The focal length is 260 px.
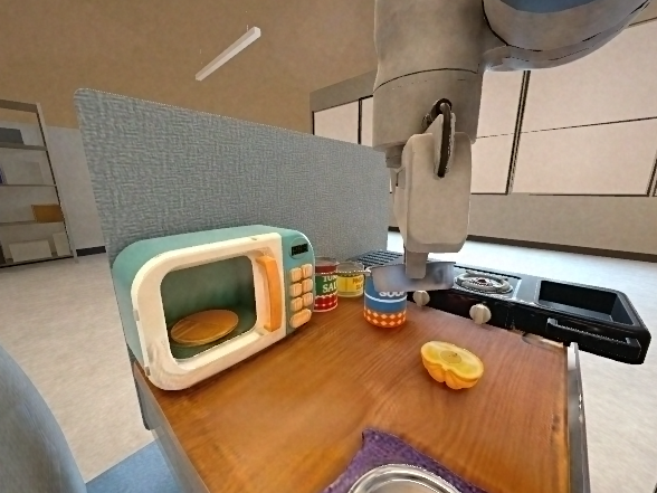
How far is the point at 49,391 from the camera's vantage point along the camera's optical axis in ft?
3.83

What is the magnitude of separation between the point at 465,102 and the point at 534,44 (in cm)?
4.5

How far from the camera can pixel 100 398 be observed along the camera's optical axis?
1126 millimetres

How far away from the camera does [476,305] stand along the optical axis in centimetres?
39.6

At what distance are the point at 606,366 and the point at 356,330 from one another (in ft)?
5.64

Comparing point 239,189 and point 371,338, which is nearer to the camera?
point 371,338

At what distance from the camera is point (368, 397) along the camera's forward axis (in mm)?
263

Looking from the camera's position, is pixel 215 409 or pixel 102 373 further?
pixel 102 373

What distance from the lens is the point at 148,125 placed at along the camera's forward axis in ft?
1.00

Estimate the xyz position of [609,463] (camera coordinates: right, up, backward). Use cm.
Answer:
(93.5, -72.2, -84.4)

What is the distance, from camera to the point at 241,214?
0.41 m

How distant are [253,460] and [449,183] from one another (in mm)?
251

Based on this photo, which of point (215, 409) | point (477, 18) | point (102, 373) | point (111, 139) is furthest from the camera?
point (102, 373)

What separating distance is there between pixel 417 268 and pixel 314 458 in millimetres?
182

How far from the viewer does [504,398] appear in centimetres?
26.0

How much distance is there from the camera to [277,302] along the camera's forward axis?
32.0cm

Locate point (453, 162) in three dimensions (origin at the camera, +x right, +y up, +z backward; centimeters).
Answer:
(7.2, 4.8, -14.7)
